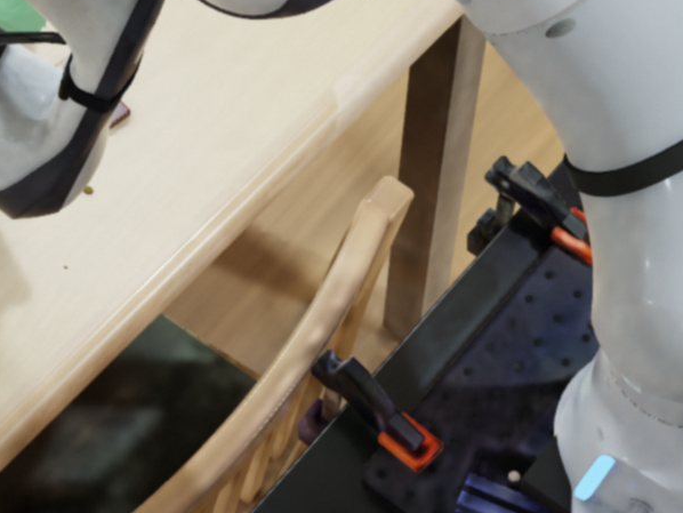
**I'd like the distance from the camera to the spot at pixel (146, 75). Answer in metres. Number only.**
1.88

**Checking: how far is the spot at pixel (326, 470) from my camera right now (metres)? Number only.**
1.62

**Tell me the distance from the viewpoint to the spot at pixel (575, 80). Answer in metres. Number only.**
1.19

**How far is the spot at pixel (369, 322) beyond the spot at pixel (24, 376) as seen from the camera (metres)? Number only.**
0.89

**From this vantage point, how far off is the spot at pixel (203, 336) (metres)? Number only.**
2.63

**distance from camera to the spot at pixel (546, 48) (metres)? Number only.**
1.18

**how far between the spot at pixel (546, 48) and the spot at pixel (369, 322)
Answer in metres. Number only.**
1.47

